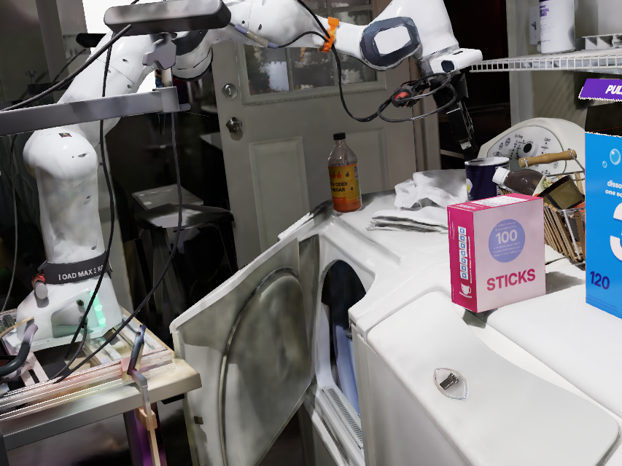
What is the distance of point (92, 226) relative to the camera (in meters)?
1.41

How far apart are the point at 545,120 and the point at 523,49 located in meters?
0.58

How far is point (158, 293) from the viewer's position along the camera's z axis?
2901mm

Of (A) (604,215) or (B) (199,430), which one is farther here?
(B) (199,430)

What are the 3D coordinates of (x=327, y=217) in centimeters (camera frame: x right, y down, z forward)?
(4.0, -3.9, 187.7)

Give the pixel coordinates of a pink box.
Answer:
(491, 238)

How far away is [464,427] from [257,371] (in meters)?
0.72

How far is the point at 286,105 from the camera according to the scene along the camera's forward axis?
3.04 m

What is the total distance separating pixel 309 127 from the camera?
121.31 inches

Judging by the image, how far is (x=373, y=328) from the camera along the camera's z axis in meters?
1.24

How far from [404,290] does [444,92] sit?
406 millimetres

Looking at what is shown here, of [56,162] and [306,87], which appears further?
[306,87]

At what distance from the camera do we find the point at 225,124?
9.874 feet

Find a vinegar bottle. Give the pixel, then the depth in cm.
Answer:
(342, 171), 174.7 cm

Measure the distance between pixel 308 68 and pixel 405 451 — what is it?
2.16m

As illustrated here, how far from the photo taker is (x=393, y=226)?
1569 mm

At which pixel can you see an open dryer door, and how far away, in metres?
[232, 330], 1.459 metres

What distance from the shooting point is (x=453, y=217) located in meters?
1.07

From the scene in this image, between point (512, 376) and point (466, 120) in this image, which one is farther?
point (466, 120)

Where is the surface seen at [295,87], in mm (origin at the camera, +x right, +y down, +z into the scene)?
(-62, -595, 3033)
